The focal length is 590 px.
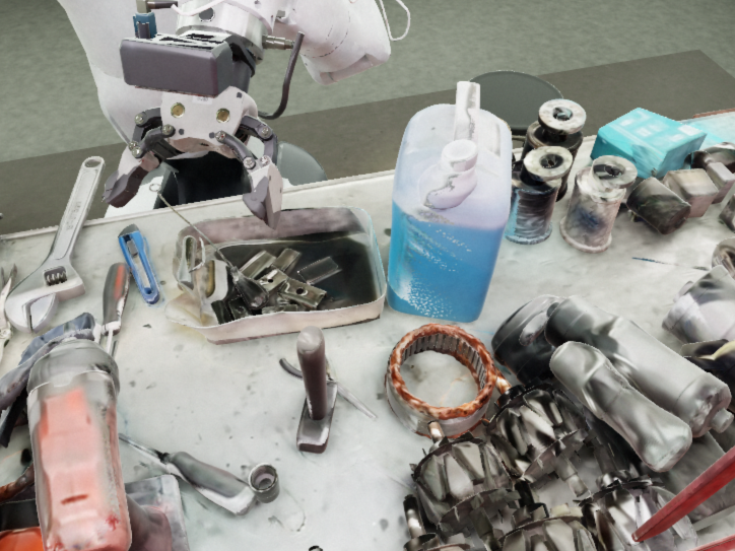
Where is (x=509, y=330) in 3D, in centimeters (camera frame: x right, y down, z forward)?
(16.1, 6.2, 66.7)

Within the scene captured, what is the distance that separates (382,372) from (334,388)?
7.6 cm

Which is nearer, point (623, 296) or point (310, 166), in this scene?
point (623, 296)

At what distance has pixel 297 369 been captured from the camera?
2.305ft

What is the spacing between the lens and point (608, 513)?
541 mm

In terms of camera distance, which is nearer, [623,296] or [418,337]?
[418,337]

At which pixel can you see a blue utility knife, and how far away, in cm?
(142,271), 79.4 cm

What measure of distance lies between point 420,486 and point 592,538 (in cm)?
16.4

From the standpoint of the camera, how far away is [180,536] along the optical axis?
1.756 ft

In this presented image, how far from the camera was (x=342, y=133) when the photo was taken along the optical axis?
2.339m

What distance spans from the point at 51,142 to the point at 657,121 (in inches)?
86.10

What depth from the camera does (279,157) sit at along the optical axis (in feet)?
5.486

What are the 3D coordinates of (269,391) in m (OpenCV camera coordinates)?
(-0.116, 0.137, 0.692)

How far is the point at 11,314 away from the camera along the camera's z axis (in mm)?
725

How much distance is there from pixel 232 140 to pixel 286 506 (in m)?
0.376

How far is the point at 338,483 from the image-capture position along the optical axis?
62.4cm

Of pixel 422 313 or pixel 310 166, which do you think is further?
pixel 310 166

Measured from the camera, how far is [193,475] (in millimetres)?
600
